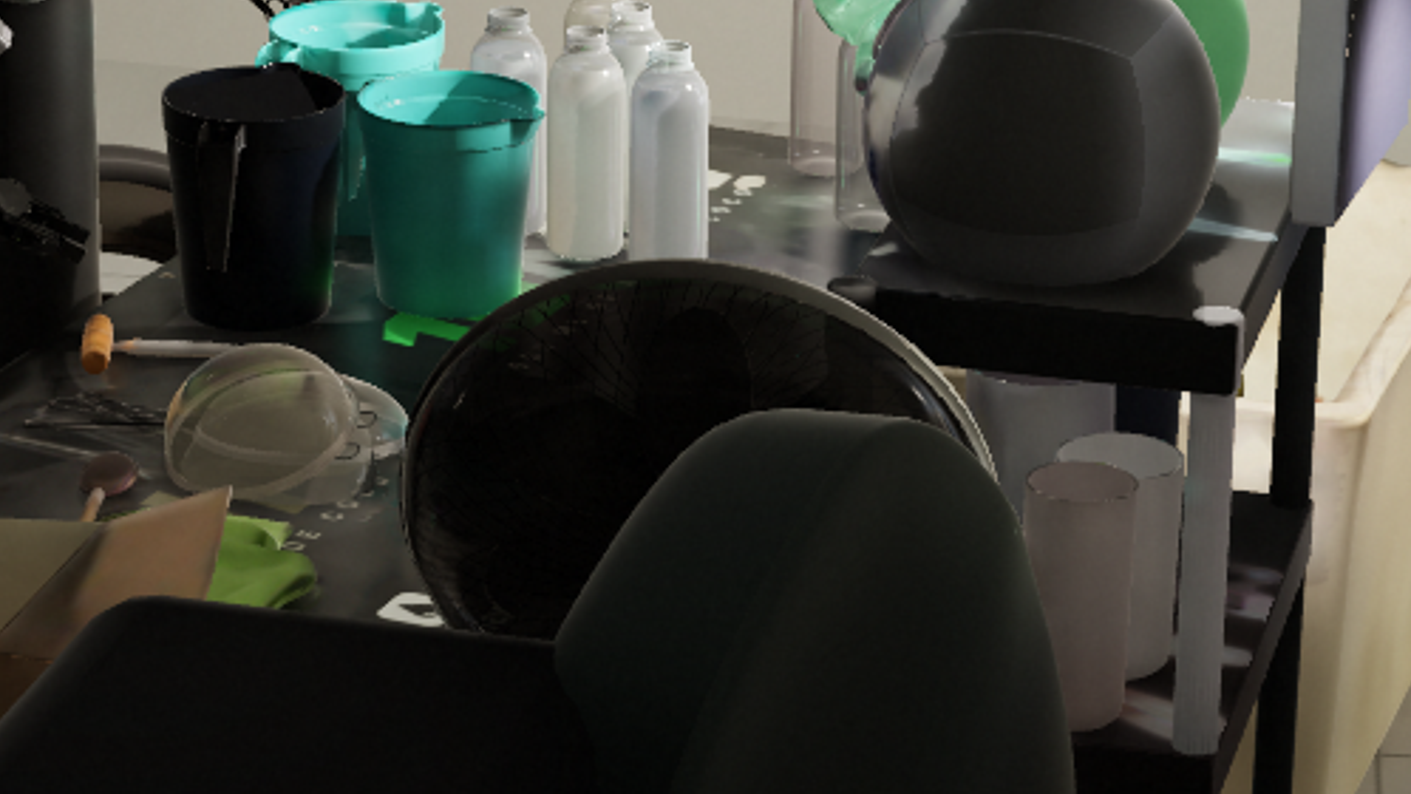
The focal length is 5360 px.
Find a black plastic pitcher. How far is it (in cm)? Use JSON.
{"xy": [267, 174], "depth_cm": 442.2}
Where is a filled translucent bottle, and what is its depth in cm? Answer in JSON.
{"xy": [579, 126], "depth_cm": 461.1}
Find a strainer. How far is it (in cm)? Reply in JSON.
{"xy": [230, 415], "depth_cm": 411.9}
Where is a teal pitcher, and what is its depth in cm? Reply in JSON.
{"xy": [426, 137], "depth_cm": 444.4}
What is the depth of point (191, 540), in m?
3.40
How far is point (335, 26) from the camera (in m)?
4.78
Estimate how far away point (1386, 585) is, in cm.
514.5
